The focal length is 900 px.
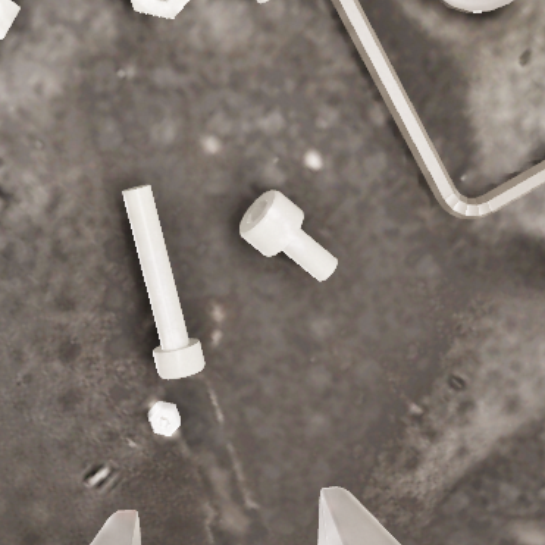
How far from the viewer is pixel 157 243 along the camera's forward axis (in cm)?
14.9

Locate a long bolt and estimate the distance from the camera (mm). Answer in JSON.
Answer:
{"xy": [175, 357], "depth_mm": 151}

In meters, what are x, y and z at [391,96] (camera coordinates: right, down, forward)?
(0.019, -0.028, 0.147)

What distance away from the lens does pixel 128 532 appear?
0.102 meters

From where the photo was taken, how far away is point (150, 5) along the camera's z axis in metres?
0.140

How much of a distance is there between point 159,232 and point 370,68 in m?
0.043

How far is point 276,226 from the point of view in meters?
0.145

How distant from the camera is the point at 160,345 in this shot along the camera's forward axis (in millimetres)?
157

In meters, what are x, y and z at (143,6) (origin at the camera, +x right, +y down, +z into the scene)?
(-0.020, -0.041, 0.140)

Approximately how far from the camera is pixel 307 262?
0.496ft

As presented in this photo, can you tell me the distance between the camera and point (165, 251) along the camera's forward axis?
150 millimetres

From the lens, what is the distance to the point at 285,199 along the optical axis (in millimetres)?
148
